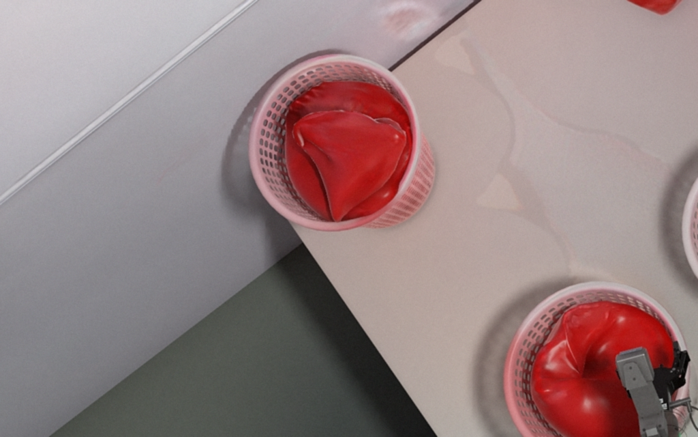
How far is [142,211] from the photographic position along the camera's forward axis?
473.7 centimetres

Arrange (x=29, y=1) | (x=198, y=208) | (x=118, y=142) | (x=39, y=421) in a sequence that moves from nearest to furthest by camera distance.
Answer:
(x=29, y=1), (x=118, y=142), (x=198, y=208), (x=39, y=421)

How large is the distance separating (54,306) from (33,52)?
34.28 inches

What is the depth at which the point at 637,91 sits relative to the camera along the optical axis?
4.622 metres

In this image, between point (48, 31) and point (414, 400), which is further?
point (414, 400)

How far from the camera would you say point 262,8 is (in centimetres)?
437.8

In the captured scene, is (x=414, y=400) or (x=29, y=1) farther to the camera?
(x=414, y=400)

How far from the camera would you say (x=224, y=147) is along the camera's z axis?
4716 millimetres

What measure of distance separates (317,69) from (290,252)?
66.5 cm

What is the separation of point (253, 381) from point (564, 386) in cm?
111.3

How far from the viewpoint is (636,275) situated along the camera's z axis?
4553mm

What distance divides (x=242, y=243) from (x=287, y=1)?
0.801 metres

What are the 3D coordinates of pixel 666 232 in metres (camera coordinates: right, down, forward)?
(0.535, 0.023, 4.551)

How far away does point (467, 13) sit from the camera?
15.600 feet

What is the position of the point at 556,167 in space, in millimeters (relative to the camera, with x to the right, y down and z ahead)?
(356, -87, 4640)

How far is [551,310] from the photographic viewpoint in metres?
4.588

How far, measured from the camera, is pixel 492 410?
4.584 metres
